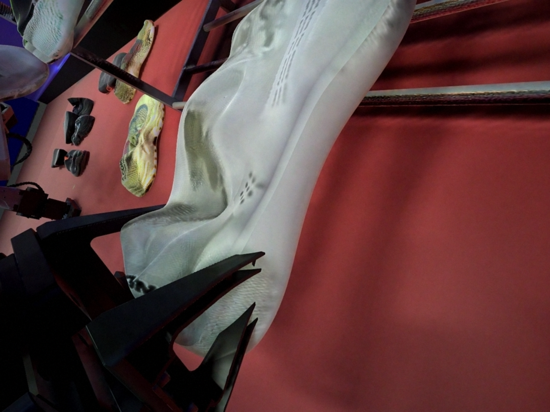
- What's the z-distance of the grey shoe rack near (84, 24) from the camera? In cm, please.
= 31.1
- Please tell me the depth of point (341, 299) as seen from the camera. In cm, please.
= 23.5
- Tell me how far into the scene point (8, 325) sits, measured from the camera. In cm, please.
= 9.7
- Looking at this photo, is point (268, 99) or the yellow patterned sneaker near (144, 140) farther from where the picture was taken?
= yellow patterned sneaker near (144, 140)
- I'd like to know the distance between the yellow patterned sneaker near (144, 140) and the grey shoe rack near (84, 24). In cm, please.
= 30.7
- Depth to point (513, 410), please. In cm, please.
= 15.1
